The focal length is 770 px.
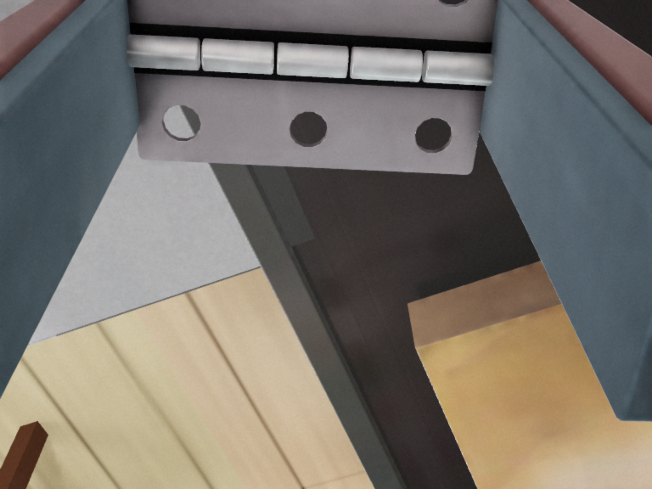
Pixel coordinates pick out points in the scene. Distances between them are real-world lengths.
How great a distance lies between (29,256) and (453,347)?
0.397ft

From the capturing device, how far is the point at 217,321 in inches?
47.85

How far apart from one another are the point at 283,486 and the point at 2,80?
55.89 inches

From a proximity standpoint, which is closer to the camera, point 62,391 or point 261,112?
point 261,112

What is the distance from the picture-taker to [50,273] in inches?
2.81

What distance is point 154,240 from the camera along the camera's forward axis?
2.225 ft

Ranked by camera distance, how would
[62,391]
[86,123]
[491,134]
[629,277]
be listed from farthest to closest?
1. [62,391]
2. [491,134]
3. [86,123]
4. [629,277]

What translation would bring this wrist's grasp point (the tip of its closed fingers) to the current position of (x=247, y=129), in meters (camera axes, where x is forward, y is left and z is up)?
(0.003, 0.009, -0.010)

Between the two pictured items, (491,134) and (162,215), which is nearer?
(491,134)

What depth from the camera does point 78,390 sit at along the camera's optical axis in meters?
1.286

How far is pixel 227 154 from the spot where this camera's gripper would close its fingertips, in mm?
18

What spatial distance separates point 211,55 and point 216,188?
559 millimetres

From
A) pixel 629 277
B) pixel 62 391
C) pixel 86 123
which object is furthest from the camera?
pixel 62 391

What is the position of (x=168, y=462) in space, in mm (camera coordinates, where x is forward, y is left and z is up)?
(1374, 282, -390)

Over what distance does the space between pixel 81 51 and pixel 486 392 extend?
12.9 centimetres

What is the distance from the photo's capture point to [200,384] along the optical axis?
1.281 metres

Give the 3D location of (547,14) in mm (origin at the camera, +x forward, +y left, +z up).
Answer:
(90, -26, 27)

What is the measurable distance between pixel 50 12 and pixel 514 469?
156 millimetres

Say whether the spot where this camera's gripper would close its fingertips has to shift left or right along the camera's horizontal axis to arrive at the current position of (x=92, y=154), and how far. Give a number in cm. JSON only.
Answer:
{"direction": "left", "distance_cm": 2.4}

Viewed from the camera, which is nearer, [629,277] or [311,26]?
[629,277]

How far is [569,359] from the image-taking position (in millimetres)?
174

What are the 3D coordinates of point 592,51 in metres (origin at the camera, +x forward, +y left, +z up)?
(0.076, -0.027, 0.019)

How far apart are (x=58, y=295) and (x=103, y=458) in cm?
75.6

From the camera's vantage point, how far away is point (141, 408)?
1.309 m

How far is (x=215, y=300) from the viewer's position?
119.5 centimetres

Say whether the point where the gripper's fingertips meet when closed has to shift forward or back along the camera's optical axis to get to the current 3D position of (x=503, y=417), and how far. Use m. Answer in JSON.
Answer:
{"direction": "forward", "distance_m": 0.076}

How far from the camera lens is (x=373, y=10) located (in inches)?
3.97
